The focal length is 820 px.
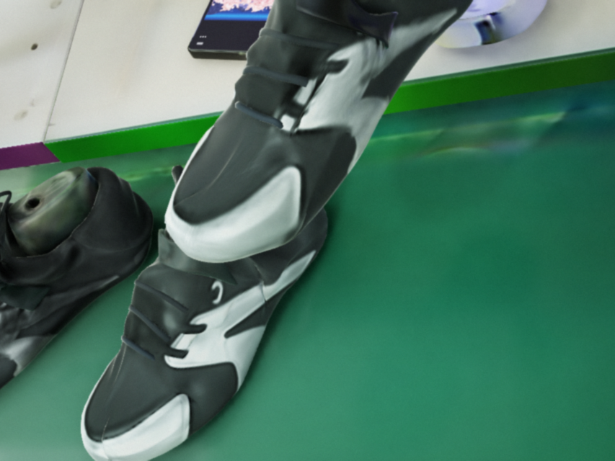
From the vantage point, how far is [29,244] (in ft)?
1.935

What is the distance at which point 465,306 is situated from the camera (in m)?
0.543

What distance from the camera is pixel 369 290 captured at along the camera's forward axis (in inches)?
22.49

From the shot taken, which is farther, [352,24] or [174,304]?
[174,304]

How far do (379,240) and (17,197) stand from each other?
1.122ft

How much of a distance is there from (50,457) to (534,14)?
462mm

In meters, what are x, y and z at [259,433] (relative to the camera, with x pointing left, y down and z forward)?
(0.032, 0.135, 0.542)

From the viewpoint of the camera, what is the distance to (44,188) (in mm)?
591

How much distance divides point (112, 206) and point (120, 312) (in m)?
0.087

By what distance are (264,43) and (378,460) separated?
0.873ft

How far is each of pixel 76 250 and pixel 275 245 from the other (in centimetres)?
24.8

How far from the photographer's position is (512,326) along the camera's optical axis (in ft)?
1.724

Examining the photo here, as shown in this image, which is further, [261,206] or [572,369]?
[572,369]

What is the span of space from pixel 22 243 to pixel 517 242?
1.143 ft

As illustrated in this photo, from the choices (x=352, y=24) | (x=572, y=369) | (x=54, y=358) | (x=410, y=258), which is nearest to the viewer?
(x=352, y=24)

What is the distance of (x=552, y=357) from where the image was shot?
50.7cm

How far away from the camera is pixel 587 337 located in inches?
19.94

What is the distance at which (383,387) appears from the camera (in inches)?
20.93

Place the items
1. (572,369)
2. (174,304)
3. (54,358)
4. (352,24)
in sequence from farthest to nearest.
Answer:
(54,358)
(174,304)
(572,369)
(352,24)

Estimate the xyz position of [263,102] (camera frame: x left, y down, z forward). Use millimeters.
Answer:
(21, -62, 395)

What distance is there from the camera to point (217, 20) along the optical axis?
68.5 cm

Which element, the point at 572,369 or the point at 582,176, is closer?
the point at 572,369

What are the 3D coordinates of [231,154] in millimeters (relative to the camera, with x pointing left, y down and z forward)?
(37, -37, 396)
